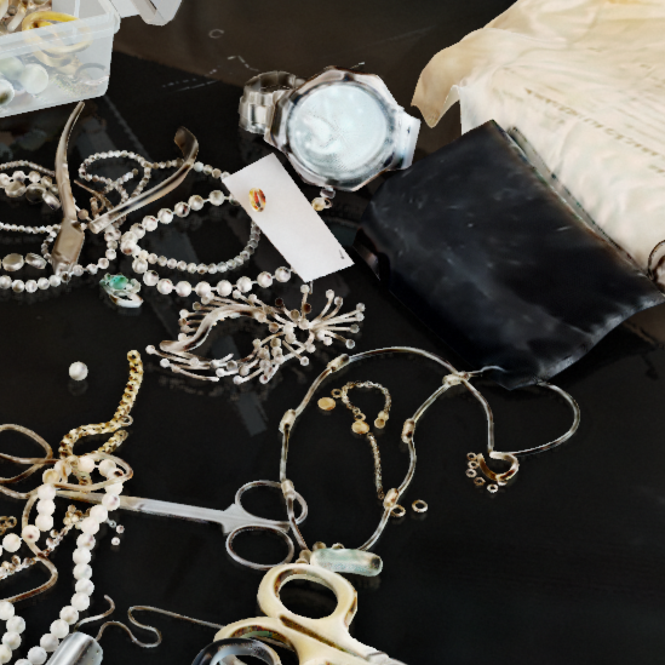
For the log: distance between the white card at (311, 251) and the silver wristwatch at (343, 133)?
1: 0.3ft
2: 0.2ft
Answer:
2
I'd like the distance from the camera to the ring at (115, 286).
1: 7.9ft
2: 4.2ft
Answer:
2
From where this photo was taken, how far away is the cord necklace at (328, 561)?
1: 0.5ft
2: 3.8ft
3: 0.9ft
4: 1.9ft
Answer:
2
